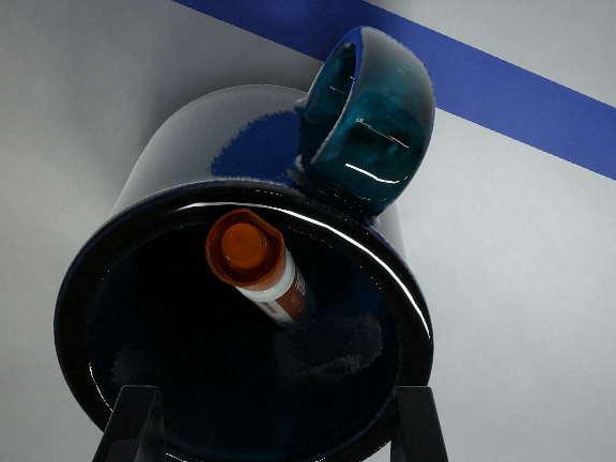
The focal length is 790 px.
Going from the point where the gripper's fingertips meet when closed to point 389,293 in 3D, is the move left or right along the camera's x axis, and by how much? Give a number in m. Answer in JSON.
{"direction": "right", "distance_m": 0.027}

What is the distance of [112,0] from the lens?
10.38 inches

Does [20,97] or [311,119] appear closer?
[311,119]

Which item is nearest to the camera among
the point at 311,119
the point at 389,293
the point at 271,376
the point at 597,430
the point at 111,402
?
the point at 389,293

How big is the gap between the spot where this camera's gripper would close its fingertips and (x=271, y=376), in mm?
120

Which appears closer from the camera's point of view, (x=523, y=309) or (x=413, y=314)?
(x=413, y=314)

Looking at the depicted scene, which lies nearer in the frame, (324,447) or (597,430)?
(324,447)

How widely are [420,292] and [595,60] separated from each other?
118 millimetres

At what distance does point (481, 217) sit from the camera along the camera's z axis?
0.988 feet

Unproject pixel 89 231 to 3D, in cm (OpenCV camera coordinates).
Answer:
(-8.4, 0.0, 30.7)

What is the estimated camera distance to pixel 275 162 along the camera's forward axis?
8.52 inches

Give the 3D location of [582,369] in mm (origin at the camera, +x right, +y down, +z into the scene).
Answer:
(116, 59, 336)

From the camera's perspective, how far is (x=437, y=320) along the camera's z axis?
0.325m

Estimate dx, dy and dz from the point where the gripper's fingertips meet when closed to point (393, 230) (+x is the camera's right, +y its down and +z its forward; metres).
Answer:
(0.031, -0.038, 0.075)

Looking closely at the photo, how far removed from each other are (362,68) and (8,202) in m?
0.161

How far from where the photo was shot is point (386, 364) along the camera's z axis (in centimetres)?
23.4

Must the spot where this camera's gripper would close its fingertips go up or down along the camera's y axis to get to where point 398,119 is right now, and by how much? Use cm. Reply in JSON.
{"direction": "up", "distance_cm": 6.6}

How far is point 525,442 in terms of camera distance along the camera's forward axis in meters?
0.356

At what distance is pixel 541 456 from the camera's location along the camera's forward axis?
0.360 m

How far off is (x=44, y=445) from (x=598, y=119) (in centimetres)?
27.4

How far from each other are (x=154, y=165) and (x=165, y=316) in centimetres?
6.7

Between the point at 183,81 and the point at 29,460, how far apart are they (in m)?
0.201

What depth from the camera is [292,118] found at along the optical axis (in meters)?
0.247

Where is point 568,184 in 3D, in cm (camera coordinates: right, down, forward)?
(9.6, -1.7, 29.4)

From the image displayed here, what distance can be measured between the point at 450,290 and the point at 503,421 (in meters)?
0.075

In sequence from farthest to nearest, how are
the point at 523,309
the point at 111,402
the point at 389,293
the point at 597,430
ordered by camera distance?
1. the point at 597,430
2. the point at 523,309
3. the point at 111,402
4. the point at 389,293

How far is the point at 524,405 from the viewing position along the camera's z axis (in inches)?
13.63
